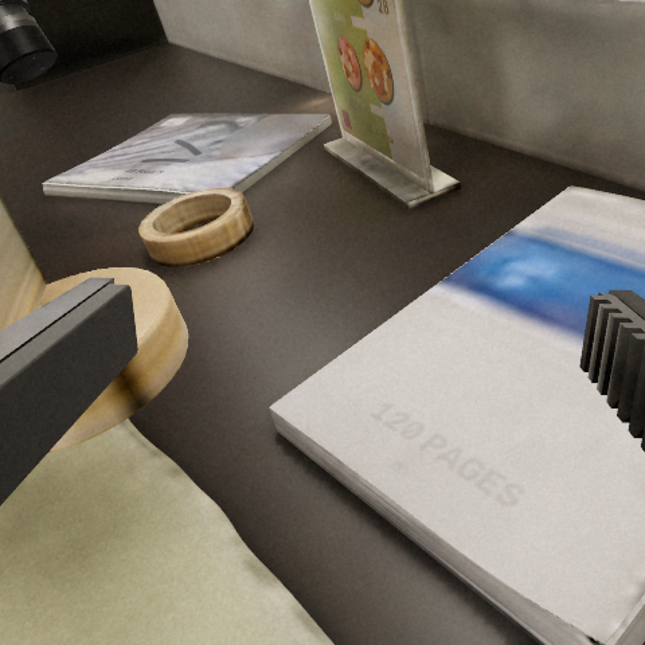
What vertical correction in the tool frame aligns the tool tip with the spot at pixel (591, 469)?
Down 12.3 centimetres.
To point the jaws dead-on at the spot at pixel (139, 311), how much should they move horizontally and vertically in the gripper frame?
Left 10.2 centimetres and down 5.7 centimetres.
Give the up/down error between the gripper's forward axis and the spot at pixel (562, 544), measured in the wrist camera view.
Down 13.5 centimetres.
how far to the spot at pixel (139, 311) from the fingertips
20.6 centimetres.
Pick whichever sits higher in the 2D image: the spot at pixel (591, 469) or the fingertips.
The fingertips.
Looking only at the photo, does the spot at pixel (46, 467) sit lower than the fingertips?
Yes.
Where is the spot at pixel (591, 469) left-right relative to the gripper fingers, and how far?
Right 9.9 centimetres.
